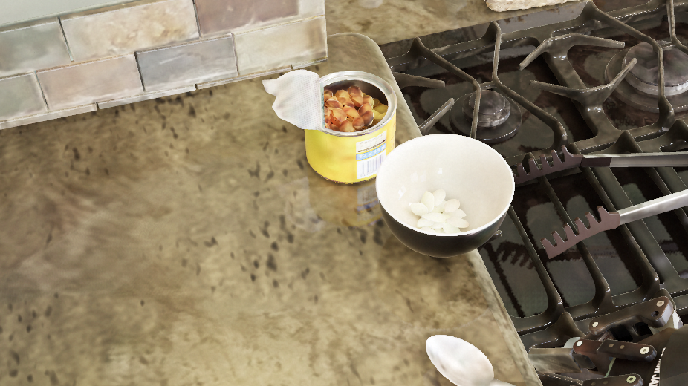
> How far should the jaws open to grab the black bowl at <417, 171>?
11.4 centimeters
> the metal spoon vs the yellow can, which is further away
the yellow can
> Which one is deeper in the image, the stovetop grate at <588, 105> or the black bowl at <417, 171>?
the stovetop grate
